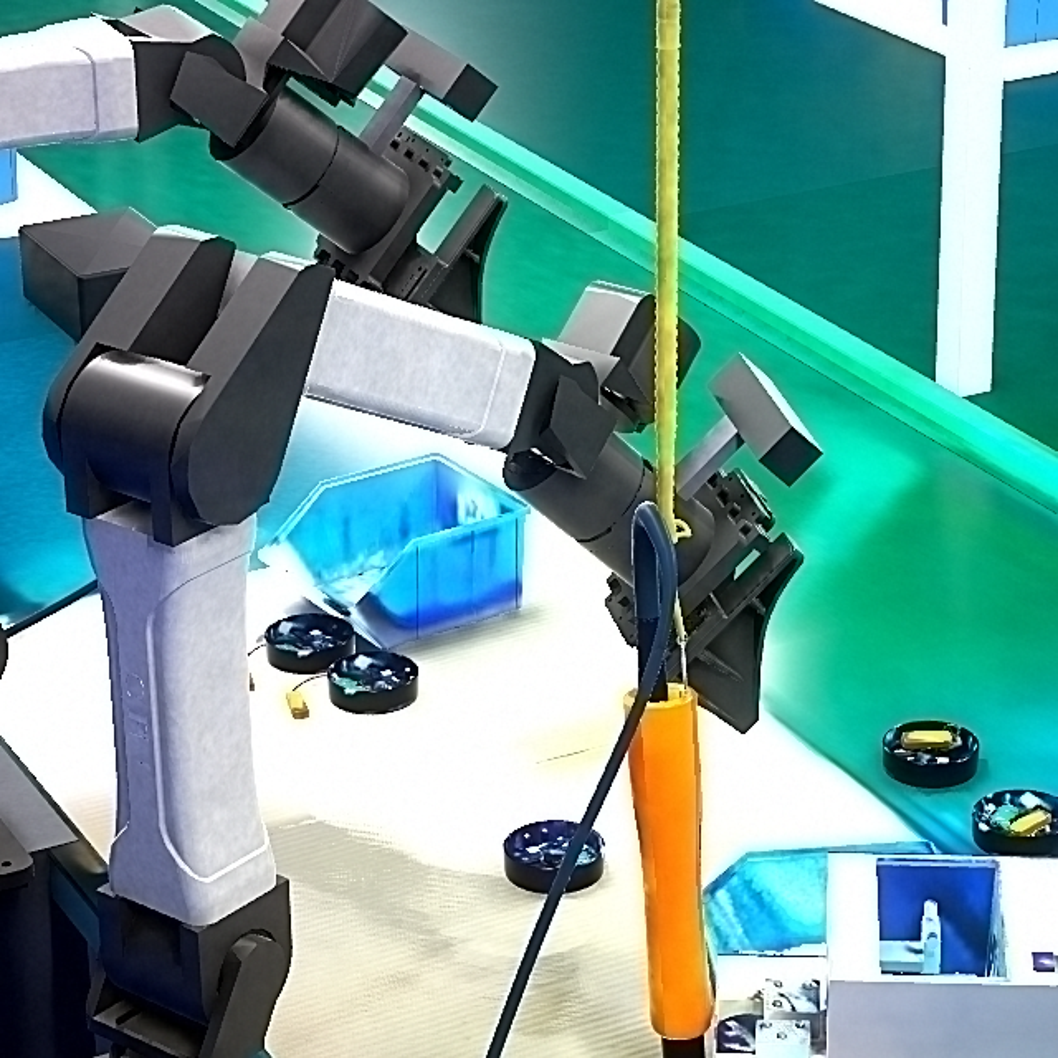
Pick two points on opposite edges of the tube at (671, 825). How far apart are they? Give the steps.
True size: about 3.1 cm
Edge pixels: (636, 827), (702, 824)
Apparent size = sqrt((702 - 636)^2 + (827 - 824)^2) = 66 px
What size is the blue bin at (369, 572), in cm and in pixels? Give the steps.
True size: about 15.6 cm
Edge pixels: (289, 582), (525, 518)
Apparent size = sqrt((525 - 289)^2 + (582 - 518)^2) = 245 px
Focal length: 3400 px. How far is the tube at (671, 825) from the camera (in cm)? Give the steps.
Distance from the camera = focal length * true size / apparent size = 3400 * 3.1 / 66 = 159.7 cm
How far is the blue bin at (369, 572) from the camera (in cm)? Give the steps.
Distance from the camera = focal length * true size / apparent size = 3400 * 15.6 / 245 = 216.5 cm
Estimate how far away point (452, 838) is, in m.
1.93
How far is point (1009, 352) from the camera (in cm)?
262.0
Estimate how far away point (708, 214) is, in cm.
293.7
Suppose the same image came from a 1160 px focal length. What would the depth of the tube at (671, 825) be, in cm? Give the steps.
Distance from the camera = focal length * true size / apparent size = 1160 * 3.1 / 66 = 54.5 cm
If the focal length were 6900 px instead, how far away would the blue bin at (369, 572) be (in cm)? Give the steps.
Distance from the camera = focal length * true size / apparent size = 6900 * 15.6 / 245 = 439.3 cm
